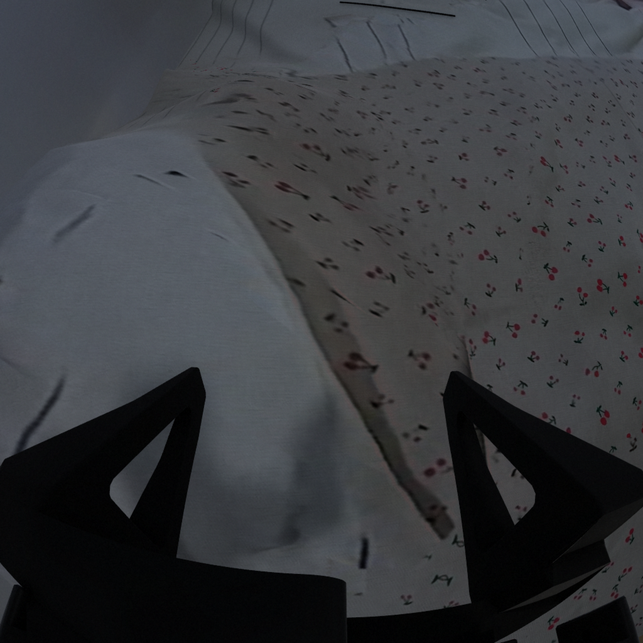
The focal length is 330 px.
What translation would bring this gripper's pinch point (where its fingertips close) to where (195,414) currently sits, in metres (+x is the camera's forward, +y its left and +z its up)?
(-0.008, 0.045, -0.010)

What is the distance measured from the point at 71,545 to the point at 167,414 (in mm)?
55

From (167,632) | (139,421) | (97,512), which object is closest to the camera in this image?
(167,632)

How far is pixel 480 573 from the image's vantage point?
7.2cm

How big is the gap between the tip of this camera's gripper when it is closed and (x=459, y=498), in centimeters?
6.2

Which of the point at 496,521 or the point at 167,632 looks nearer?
the point at 167,632

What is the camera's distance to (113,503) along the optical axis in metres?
0.058

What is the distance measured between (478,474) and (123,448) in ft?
0.334

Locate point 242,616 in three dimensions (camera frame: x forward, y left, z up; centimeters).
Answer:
(2.9, 1.0, -3.7)

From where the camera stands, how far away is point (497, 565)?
0.064 meters

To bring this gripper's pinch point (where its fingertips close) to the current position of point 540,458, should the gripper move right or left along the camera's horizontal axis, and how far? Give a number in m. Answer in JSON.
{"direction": "right", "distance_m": 0.046}

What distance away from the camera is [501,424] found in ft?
0.245

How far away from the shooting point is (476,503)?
0.086 m

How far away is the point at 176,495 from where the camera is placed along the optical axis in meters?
0.089

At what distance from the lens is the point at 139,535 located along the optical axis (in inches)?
2.59

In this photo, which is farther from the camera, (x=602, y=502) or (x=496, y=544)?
(x=496, y=544)

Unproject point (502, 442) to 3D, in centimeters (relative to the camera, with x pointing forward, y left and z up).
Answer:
(7.4, -4.6, -3.1)

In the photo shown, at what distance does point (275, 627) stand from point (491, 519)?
8.3 centimetres

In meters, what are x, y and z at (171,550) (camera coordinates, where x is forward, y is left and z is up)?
(0.080, 0.047, -0.072)

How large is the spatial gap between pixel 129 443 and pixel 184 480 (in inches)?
1.43

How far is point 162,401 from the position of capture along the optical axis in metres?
0.085

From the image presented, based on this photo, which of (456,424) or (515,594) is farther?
(456,424)

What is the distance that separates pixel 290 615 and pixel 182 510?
0.080m

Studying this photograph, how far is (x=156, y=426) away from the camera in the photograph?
81 mm

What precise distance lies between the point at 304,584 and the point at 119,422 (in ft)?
0.190

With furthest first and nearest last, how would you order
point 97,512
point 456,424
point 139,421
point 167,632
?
point 456,424 → point 139,421 → point 97,512 → point 167,632
